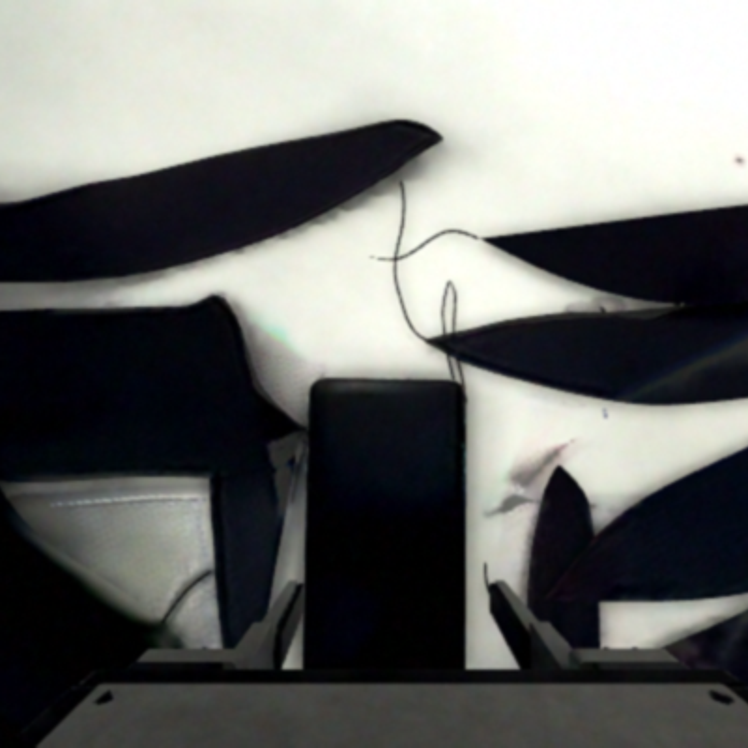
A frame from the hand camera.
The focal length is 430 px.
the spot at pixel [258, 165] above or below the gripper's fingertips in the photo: Above.
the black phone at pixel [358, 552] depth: 22 cm.
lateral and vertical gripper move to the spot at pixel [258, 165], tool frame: Left 7 cm / up 22 cm.
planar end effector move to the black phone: Left 2 cm / up 1 cm.
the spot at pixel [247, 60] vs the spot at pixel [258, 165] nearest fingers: The spot at pixel [258, 165].
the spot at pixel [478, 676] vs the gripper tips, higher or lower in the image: Lower.
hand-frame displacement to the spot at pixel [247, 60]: Left 8 cm / up 28 cm / forward 3 cm.
